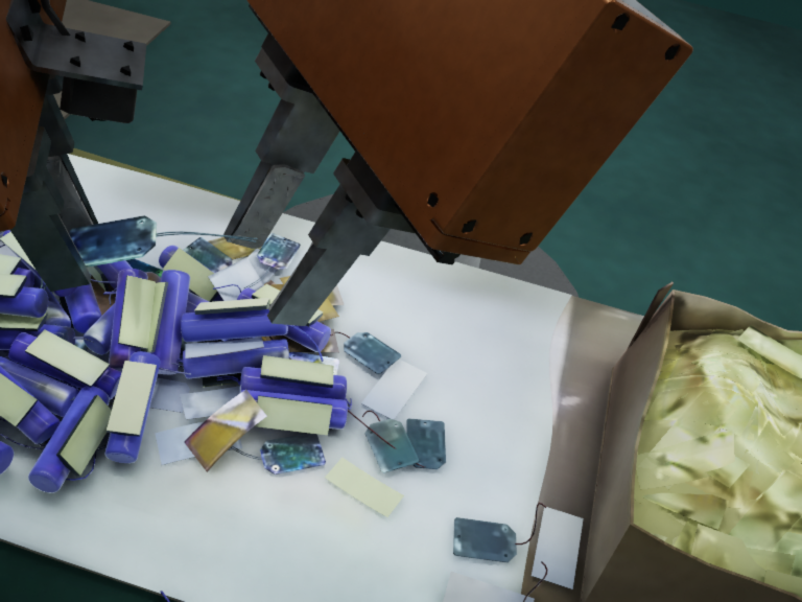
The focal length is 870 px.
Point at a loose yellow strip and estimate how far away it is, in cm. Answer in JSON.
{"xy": [376, 494], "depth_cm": 51.6}
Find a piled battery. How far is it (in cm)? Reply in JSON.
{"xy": [30, 297], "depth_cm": 53.3}
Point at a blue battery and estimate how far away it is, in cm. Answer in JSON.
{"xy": [222, 326], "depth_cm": 54.8}
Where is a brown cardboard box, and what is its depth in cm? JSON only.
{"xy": [647, 562], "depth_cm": 43.8}
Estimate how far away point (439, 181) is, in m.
0.25
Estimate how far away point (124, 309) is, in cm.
54.2
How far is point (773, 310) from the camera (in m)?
1.91
